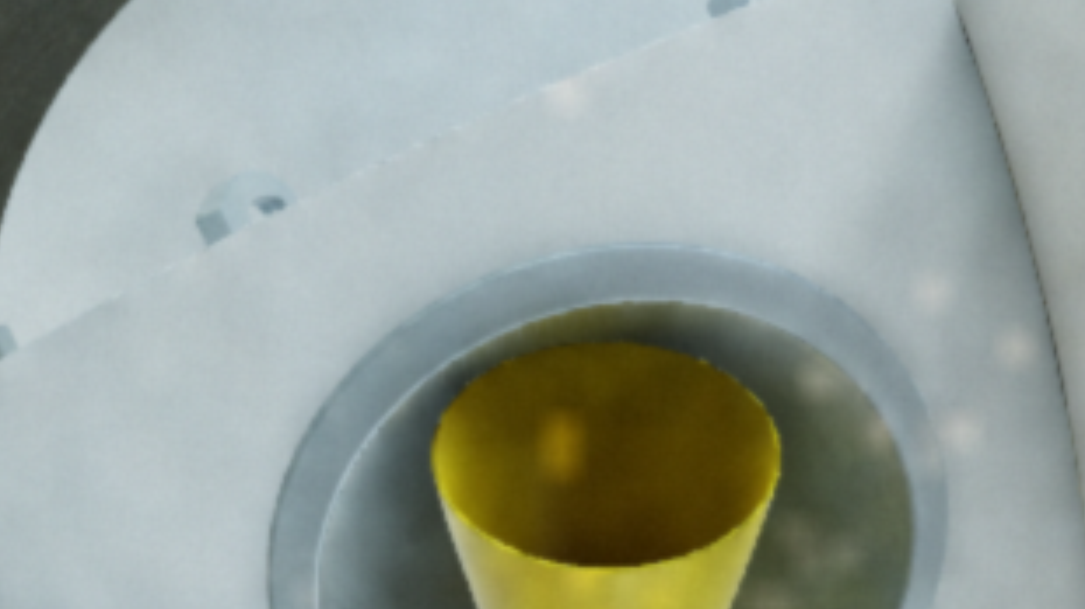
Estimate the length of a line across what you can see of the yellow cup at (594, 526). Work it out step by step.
Actual size ~ 7.1 cm
Opposite edges: (431, 465), (738, 580)
Size in pixels = sqrt((738 - 431)**2 + (580 - 465)**2) = 328 px
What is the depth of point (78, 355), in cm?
14.9
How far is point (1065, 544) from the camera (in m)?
0.200
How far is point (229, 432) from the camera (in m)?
0.157
